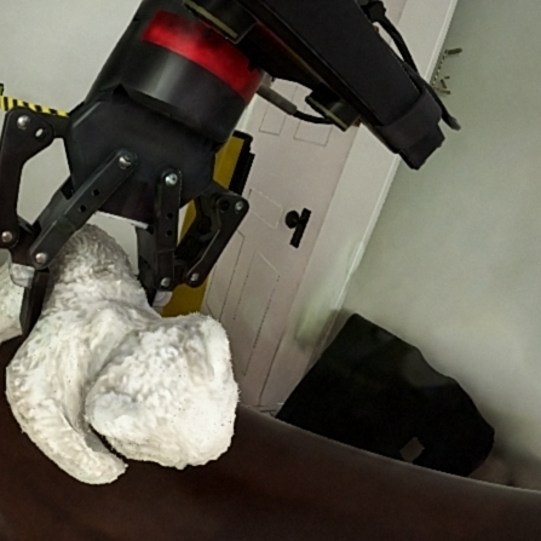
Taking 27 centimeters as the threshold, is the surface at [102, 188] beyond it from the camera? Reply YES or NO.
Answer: NO.
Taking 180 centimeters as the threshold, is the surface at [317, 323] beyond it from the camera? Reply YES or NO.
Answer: NO.
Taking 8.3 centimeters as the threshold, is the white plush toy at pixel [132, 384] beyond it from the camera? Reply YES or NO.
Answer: YES.
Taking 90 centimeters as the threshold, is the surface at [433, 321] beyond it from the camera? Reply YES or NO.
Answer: NO.
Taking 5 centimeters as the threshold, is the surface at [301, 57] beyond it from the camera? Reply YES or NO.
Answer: YES.
